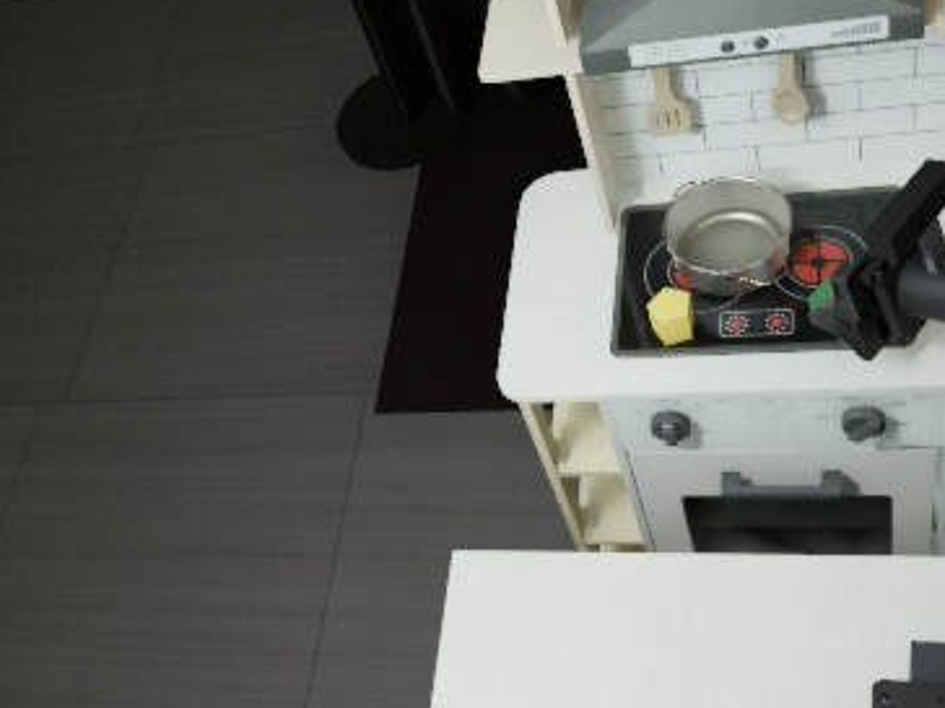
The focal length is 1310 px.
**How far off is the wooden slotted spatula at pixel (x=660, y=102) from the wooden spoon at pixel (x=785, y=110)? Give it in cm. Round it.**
approx. 12 centimetres

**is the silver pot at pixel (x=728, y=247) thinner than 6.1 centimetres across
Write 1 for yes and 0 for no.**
0

